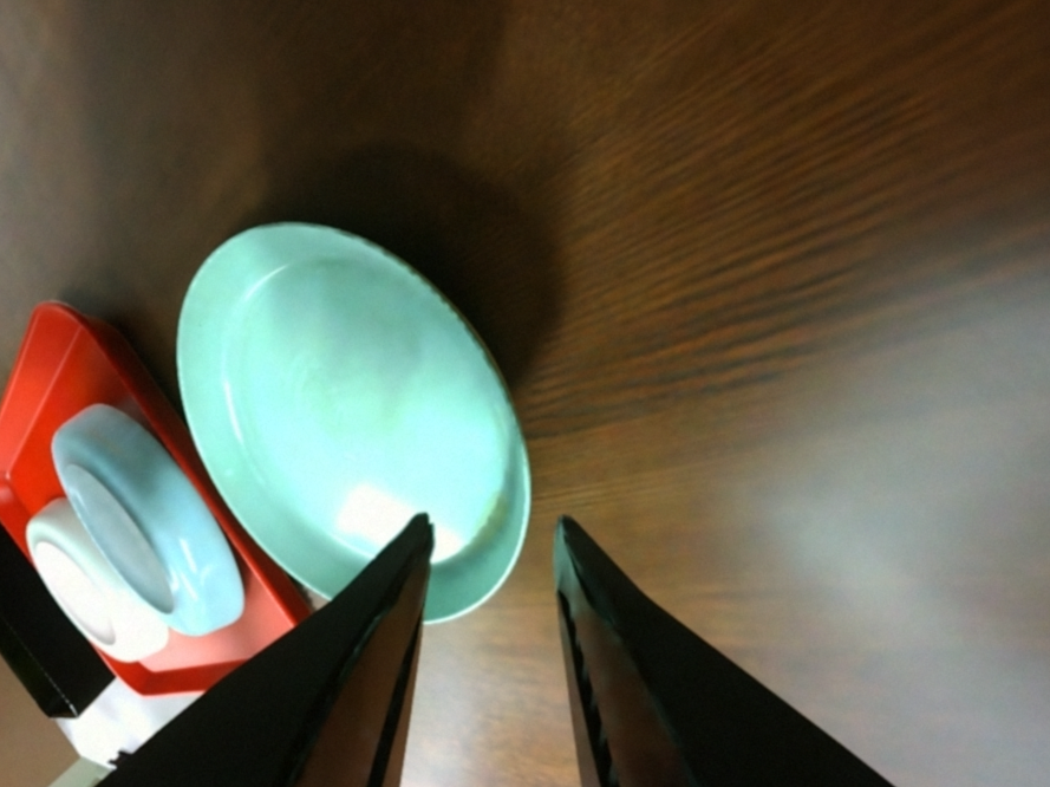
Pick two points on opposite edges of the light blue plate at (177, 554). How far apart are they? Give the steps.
True span ≈ 16.4 cm
Opposite edges: (75, 416), (223, 626)
Apparent span = √((223 − 75)² + (626 − 416)²) = 257 px
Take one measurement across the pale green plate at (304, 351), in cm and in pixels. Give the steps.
True span ≈ 18.4 cm
Opposite edges: (222, 245), (487, 599)
Apparent span = √((487 − 222)² + (599 − 245)²) = 442 px
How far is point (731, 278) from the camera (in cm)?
10.4
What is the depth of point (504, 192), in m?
0.120
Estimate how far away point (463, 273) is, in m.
0.133
